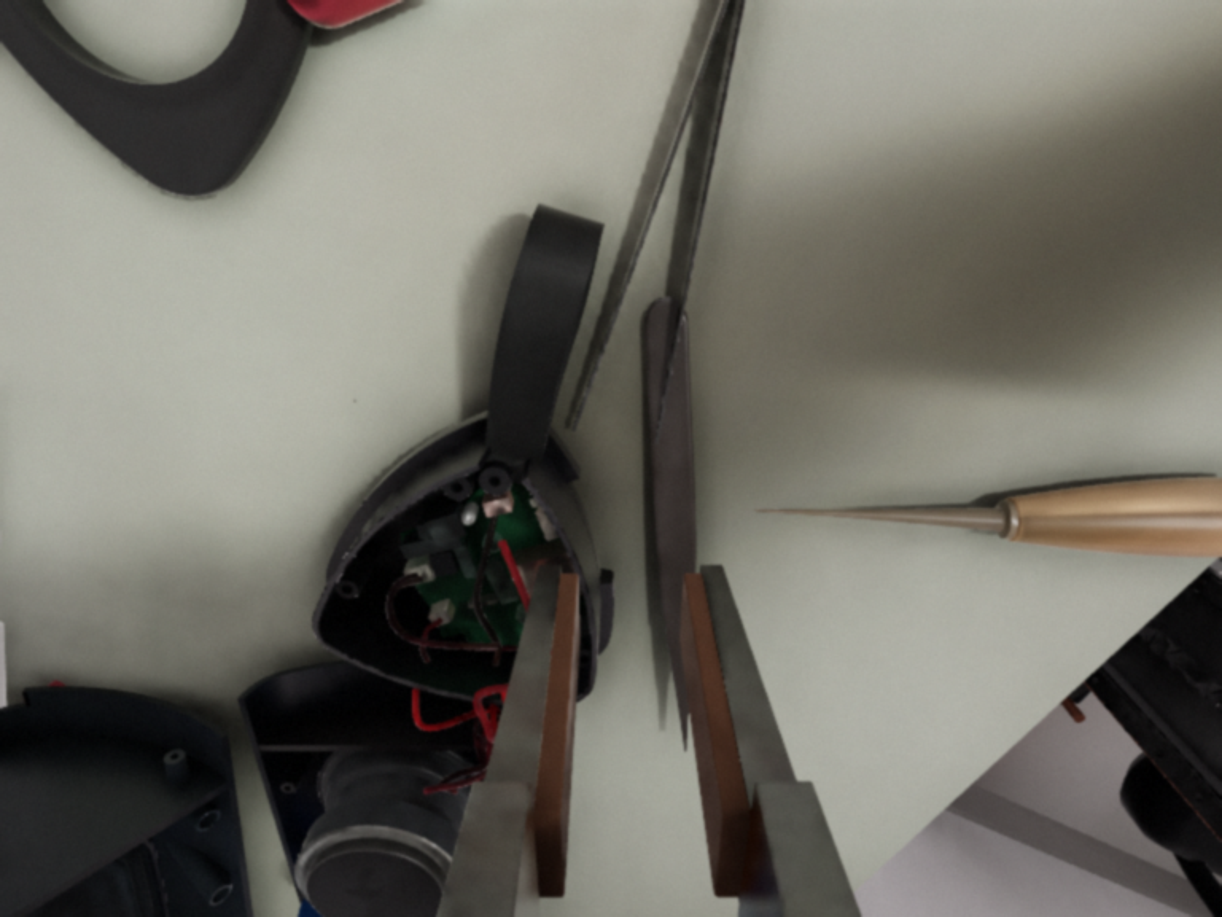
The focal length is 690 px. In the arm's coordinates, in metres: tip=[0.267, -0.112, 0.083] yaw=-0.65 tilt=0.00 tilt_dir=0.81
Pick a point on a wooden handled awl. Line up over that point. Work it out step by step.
Wooden handled awl: pixel (1167, 508)
Going straight down, the gripper lands at: (624, 471)
Error right in the picture ≈ 0.122 m
Error up in the picture ≈ -0.002 m
Picture right, in the arm's axes = (cos(yaw), sin(yaw)) = (cos(-0.65), sin(-0.65)) = (0.796, -0.605)
Picture up, in the arm's axes = (-sin(yaw), cos(yaw)) = (0.605, 0.796)
Move = error right × picture right + error up × picture up = 0.122 × (0.796, -0.605) + (-0.002) × (0.605, 0.796) = (0.096, -0.075) m
Target = tip + move = (0.267, -0.112) + (0.096, -0.075) = (0.363, -0.187) m
Distance to move = √(0.096² + (-0.075)²) = 0.122 m
Lined up before the move (within 0.02 m)? 0.122 ≥ 0.02, so no
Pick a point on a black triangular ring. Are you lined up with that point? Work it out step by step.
Black triangular ring: pixel (145, 134)
Going straight down, the gripper lands at: (624, 471)
Error right in the picture ≈ -0.092 m
Error up in the picture ≈ 0.075 m
Picture right, in the arm's axes = (cos(yaw), sin(yaw)) = (cos(-0.65), sin(-0.65)) = (0.796, -0.605)
Picture up, in the arm's axes = (-sin(yaw), cos(yaw)) = (0.605, 0.796)
Move = error right × picture right + error up × picture up = -0.092 × (0.796, -0.605) + 0.075 × (0.605, 0.796) = (-0.028, 0.115) m
Target = tip + move = (0.267, -0.112) + (-0.028, 0.115) = (0.239, 0.003) m
Distance to move = √((-0.028)² + 0.115²) = 0.118 m
Lined up (within 0.02 m)? 0.118 ≥ 0.02, so no
